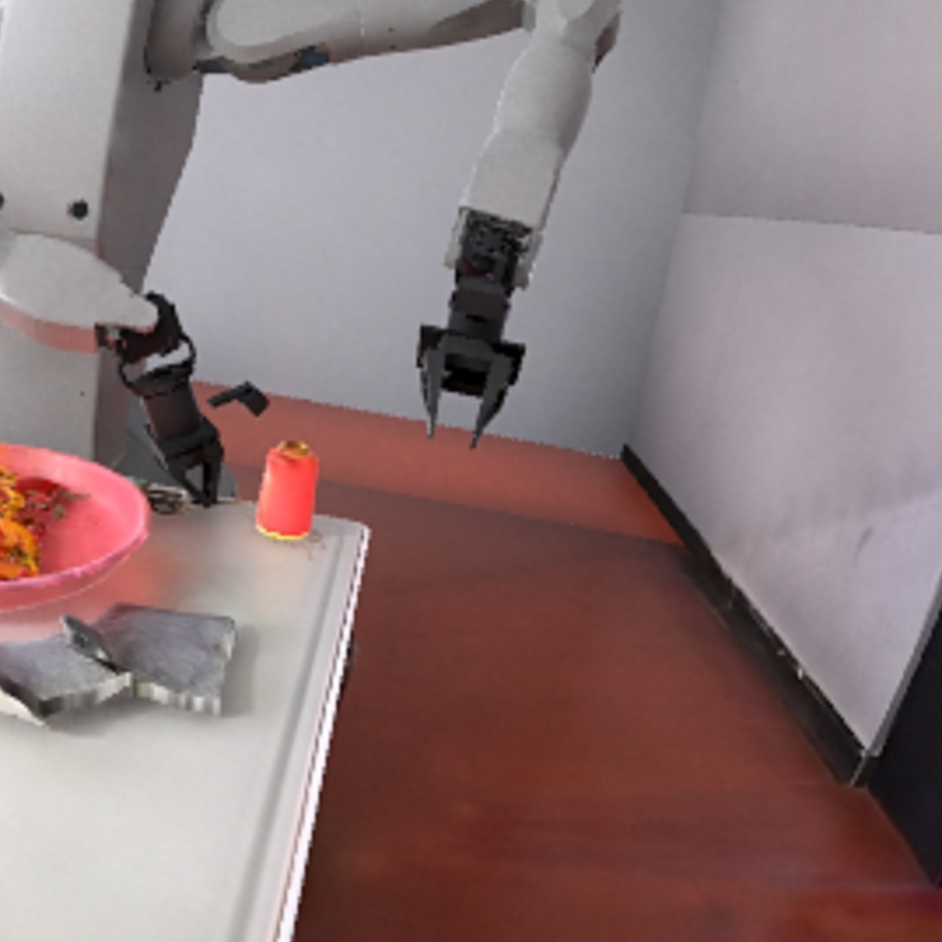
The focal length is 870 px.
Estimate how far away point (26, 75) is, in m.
0.93
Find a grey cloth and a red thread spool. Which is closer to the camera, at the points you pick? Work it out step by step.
Grey cloth: pixel (166, 649), depth ≈ 66.6 cm
Red thread spool: pixel (285, 488), depth ≈ 93.8 cm
Comparison: 66.6 < 93.8
Closer: grey cloth
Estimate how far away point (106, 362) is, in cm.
112.3
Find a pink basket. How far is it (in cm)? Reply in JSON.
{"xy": [92, 548], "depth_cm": 83.0}
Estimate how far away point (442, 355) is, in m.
0.79
